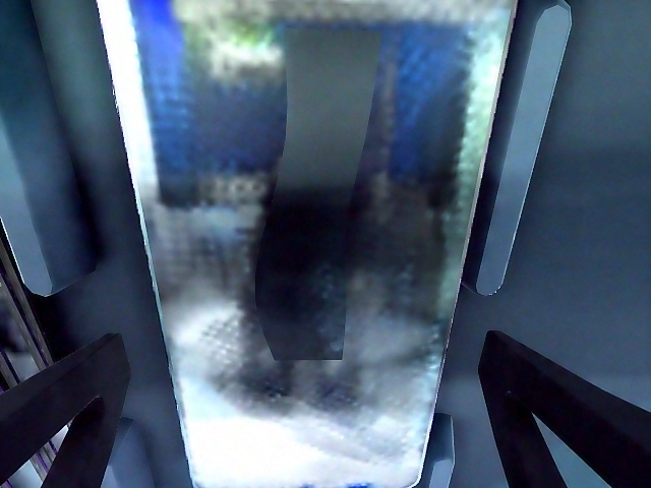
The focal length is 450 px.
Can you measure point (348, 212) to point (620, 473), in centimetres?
They're about 6.6 centimetres apart.

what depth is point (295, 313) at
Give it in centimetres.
Around 11.3 centimetres.

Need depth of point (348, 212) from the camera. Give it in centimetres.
Depth: 10.1 centimetres.

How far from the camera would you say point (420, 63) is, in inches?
It's roughly 3.4 inches from the lens.

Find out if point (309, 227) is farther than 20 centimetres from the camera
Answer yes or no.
no

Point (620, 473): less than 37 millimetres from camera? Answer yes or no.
no

